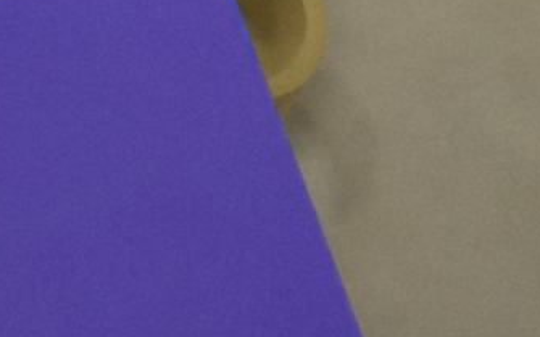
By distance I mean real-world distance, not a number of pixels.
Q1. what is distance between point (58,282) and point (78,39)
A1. about 1.6 inches

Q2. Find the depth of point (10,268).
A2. about 22.0 inches

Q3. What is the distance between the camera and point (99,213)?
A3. about 22.4 inches

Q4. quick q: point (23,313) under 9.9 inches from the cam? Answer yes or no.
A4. no

